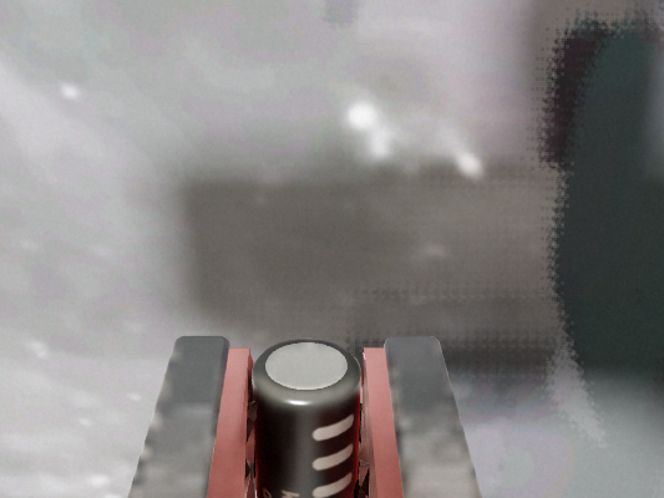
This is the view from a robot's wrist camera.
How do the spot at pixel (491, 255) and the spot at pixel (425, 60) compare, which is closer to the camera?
the spot at pixel (425, 60)
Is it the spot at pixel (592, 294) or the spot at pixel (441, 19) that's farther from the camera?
the spot at pixel (592, 294)
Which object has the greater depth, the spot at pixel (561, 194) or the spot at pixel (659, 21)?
the spot at pixel (561, 194)
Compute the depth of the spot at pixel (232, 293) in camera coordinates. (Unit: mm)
around 189 mm
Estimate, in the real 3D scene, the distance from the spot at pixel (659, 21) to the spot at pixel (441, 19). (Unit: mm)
around 36 mm
